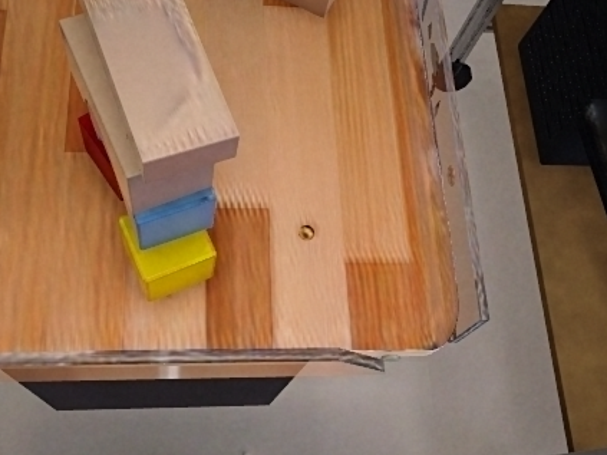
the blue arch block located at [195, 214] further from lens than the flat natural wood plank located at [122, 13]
yep

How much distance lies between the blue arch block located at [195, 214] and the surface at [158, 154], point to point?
55 mm

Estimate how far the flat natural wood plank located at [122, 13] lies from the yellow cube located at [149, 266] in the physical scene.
93 mm

